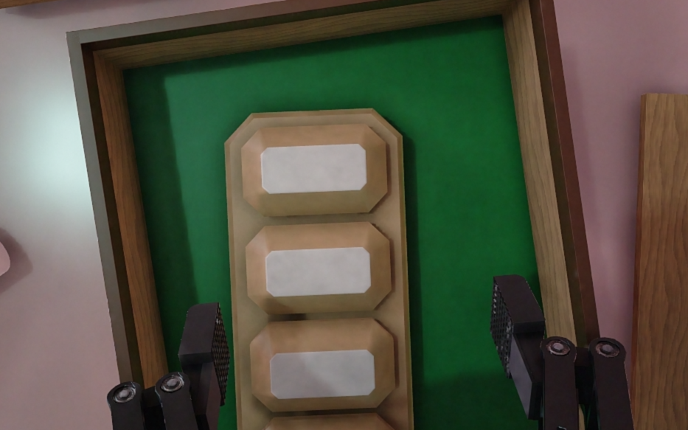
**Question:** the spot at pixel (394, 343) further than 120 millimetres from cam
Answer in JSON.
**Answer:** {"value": true}

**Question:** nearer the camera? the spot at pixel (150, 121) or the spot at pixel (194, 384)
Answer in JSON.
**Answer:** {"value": "spot at pixel (194, 384)"}

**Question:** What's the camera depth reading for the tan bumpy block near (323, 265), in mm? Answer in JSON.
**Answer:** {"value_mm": 196}

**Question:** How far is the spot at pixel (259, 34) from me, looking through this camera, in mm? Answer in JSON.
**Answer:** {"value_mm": 204}

